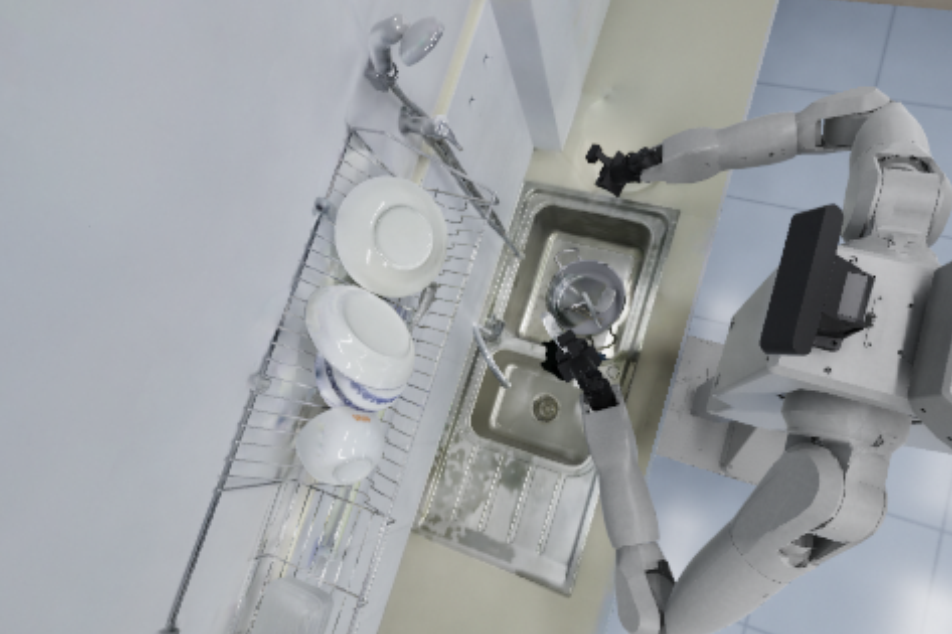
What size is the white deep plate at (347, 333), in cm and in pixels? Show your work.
True size ≈ 20.1 cm
Edges: (315, 289), (407, 382)
Size in pixels = √((407 − 315)² + (382 − 289)²) = 131 px
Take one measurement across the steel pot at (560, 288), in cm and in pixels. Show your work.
True size ≈ 26.6 cm
Edges: (550, 279), (619, 316)
Size in pixels = √((619 − 550)² + (316 − 279)²) = 78 px
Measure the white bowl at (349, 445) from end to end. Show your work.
True size ≈ 13.3 cm
Edges: (296, 445), (384, 445)
Size in pixels = 384 − 296 = 88 px
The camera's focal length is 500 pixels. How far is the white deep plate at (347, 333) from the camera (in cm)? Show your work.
Depth = focal length × true size / size in pixels = 500 × 20.1 / 131 = 76.7 cm
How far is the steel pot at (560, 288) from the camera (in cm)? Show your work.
Depth = focal length × true size / size in pixels = 500 × 26.6 / 78 = 170.5 cm
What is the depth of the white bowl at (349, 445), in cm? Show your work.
Depth = focal length × true size / size in pixels = 500 × 13.3 / 88 = 75.6 cm
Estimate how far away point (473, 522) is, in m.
1.478
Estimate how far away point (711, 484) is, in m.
2.133
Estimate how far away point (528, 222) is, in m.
1.618
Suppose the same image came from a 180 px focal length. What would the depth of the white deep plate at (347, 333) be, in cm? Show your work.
Depth = focal length × true size / size in pixels = 180 × 20.1 / 131 = 27.6 cm
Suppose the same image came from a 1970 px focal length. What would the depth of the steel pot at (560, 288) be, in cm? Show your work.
Depth = focal length × true size / size in pixels = 1970 × 26.6 / 78 = 671.8 cm
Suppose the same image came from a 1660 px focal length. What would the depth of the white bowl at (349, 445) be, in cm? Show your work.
Depth = focal length × true size / size in pixels = 1660 × 13.3 / 88 = 250.9 cm
